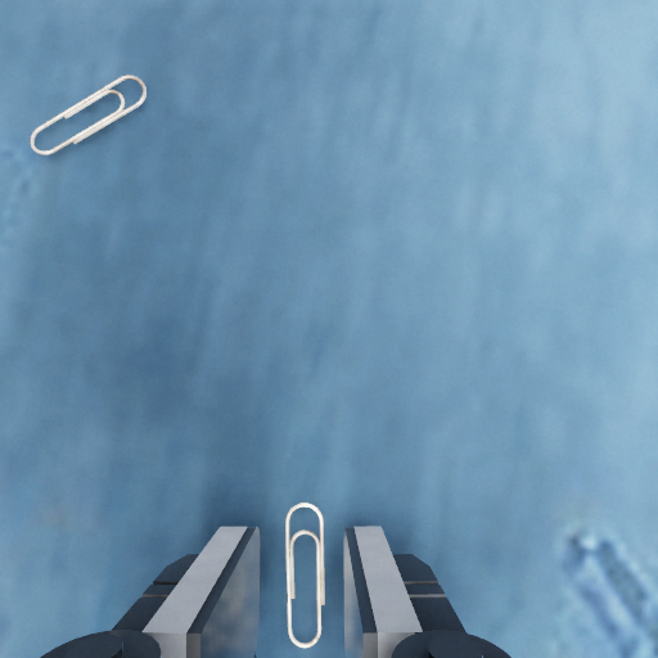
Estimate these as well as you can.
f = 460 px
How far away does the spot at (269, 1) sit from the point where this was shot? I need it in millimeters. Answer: 104
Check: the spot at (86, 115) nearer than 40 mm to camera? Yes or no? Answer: No.
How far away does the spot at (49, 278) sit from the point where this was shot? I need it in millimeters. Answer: 98
